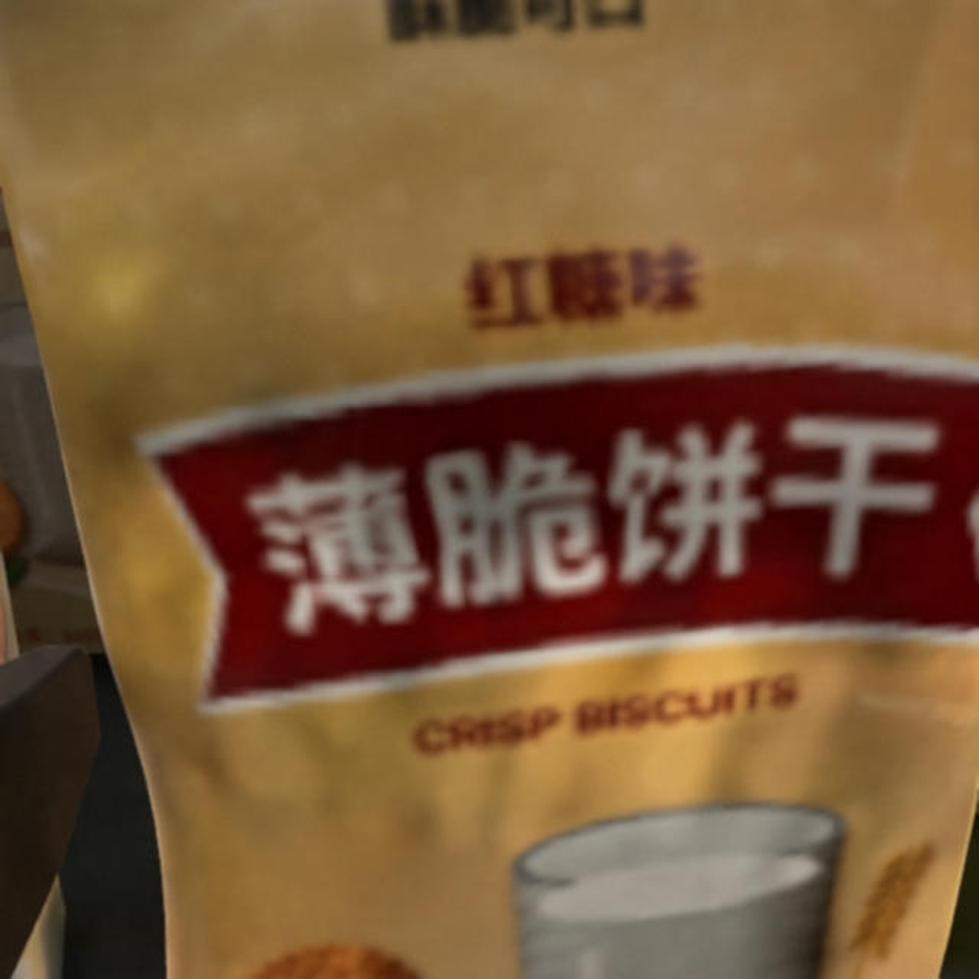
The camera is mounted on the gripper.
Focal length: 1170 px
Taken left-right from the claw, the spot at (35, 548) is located ninety-five millimetres left.
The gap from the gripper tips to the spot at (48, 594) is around one hundred fifty-six millimetres.
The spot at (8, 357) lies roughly one hundred forty-nine millimetres from the fingertips.
